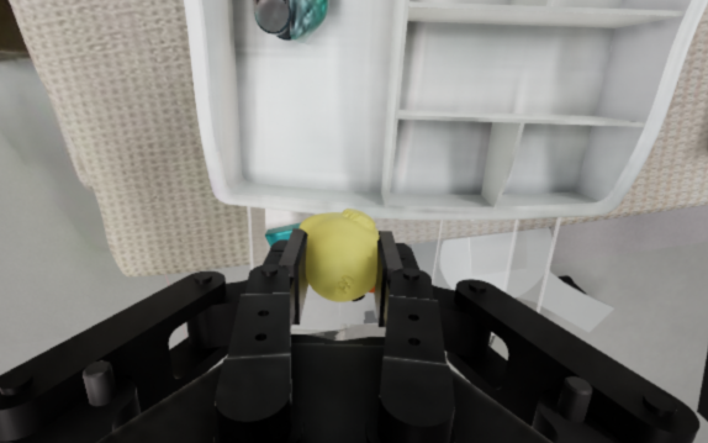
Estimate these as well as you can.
Distance from camera: which is greater, the yellow rubber duck at (339,259) or point (378,357)? Answer in JSON.
Answer: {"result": "yellow rubber duck at (339,259)"}
is point (269,327) closer than 0.11 metres to the camera
Answer in JSON.
Answer: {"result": true}
Verify: point (151,310) has smaller depth from the camera than point (402,184). Answer in JSON.
Answer: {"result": true}
What's the depth of point (202,5) in this frame? Answer in meters. Answer in JSON.
Answer: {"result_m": 0.166}
Next, the distance between the yellow rubber duck at (339,259) and point (526,168). Answer in meters. Answer in JSON.
Answer: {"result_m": 0.147}
Point (418,64) is how far from the camera? Answer in meters. Answer in JSON.
Answer: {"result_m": 0.214}
How long would a straight line from point (269,327) to point (378,357) be? Answer in meters. Answer in JSON.
Answer: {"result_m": 0.024}
How far does the camera sit from point (526,168)? Answer in meters. Answer in JSON.
Answer: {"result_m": 0.234}
